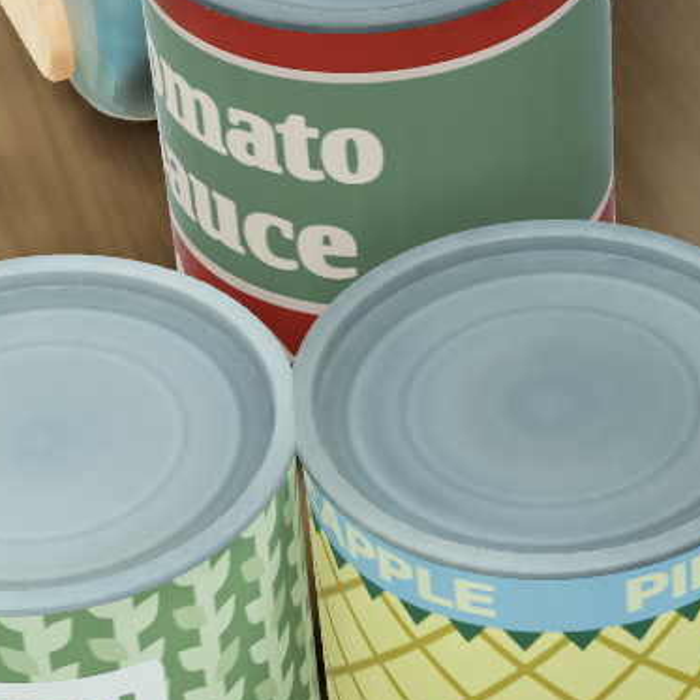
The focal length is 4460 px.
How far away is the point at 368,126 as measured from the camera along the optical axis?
57.4cm

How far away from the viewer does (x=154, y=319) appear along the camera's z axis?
1.853 ft

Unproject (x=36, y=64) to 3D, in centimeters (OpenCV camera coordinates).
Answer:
(-4.9, -4.4, 69.1)

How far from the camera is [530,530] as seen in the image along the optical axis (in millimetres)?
531

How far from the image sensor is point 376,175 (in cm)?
57.9

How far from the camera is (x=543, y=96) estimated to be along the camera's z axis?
58.2cm

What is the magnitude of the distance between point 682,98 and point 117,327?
0.459 ft

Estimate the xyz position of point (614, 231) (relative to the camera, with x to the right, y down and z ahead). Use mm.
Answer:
(34, -15, 567)

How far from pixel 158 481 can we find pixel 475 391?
0.135 ft

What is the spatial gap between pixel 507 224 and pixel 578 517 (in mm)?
52

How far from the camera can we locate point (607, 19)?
594 mm

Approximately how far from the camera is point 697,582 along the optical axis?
1.740 ft

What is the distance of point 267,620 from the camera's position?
547mm

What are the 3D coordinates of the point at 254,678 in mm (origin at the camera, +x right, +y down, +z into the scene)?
(-12, 40, 549)

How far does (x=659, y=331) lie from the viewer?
556 mm

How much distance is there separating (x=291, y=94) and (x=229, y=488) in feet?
0.20
